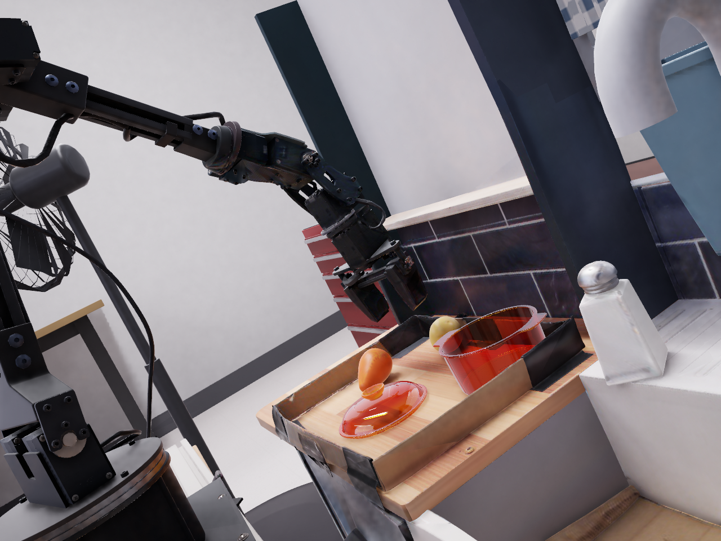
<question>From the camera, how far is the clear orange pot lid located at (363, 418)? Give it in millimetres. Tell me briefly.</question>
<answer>Roughly 540 millimetres from the viewpoint.</answer>
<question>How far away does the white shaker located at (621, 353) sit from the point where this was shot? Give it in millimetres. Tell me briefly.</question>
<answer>Depth: 417 millimetres.</answer>
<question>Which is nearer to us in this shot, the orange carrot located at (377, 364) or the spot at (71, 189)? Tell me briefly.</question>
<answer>It looks like the orange carrot located at (377, 364) is nearer.</answer>
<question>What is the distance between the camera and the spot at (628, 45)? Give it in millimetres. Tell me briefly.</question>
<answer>Roughly 269 millimetres from the viewpoint.</answer>
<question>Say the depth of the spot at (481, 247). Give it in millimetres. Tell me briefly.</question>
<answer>644 millimetres.</answer>
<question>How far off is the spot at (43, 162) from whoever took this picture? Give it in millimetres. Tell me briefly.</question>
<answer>1291 millimetres, roughly.</answer>
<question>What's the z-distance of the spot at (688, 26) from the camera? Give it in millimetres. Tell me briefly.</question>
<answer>About 400 millimetres.</answer>
